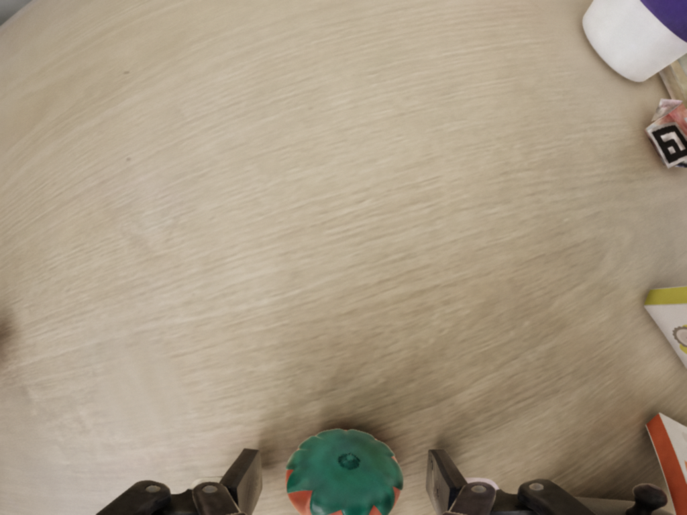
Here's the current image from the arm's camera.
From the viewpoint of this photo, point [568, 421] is 13.9 centimetres away.
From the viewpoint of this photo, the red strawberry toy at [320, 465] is 10.8 centimetres away.
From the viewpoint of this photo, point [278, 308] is 14.7 centimetres away.
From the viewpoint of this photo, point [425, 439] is 13.9 centimetres away.
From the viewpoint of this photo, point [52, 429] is 13.7 centimetres away.
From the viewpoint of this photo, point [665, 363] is 14.2 centimetres away.
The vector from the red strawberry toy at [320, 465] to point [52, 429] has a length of 16.8 centimetres.
